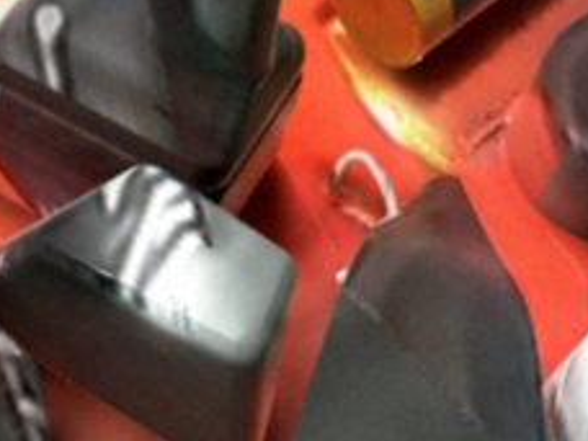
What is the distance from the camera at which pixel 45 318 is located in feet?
1.273

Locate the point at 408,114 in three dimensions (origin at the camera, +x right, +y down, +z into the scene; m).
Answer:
(0.042, -0.039, 0.495)

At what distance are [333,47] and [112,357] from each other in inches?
6.91

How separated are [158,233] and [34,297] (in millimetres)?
49

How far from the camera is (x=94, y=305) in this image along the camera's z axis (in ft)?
1.192

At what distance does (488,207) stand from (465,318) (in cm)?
11.3

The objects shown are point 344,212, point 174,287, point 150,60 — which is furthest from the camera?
point 344,212

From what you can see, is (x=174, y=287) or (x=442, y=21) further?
(x=442, y=21)

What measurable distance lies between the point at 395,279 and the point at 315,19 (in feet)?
0.503

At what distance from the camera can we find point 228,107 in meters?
0.379

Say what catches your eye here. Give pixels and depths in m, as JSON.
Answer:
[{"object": "white cable tie", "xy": [393, 210], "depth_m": 0.454}, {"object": "dark grey panel", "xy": [429, 406], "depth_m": 0.345}, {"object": "glossy wedge-shaped block", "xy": [192, 333], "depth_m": 0.347}]

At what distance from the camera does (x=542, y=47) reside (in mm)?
520

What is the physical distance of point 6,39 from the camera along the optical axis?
1.277 feet

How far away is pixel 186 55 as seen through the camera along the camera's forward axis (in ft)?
1.212

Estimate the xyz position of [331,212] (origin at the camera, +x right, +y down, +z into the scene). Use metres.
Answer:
(0.013, -0.003, 0.470)

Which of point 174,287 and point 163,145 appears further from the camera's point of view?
point 163,145

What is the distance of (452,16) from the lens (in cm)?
48.1

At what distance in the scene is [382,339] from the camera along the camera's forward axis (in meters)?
0.370
